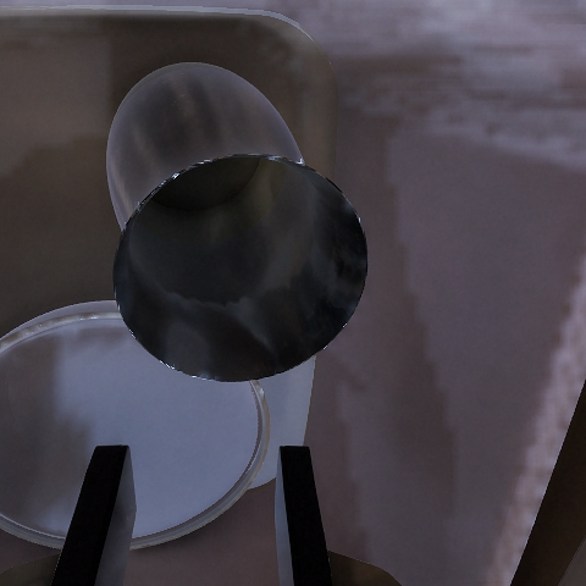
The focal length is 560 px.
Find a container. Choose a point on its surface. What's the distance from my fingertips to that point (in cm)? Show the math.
Where the fingertips would meet: at (203, 475), depth ≈ 12.3 cm
Container: at (297, 288), depth ≈ 20.9 cm
Forward = object depth - fingertip depth = 20.9 - 12.3 = 8.6 cm
Right of the fingertips ≈ 3.1 cm
Down from the fingertips ≈ -4.2 cm
Total distance = sqrt(forward^2 + right^2 + down^2) = sqrt(8.6^2 + 3.1^2 + (-4.2)^2) = 10.1 cm
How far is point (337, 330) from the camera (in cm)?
18.4
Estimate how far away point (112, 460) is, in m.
0.112
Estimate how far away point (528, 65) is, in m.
0.152
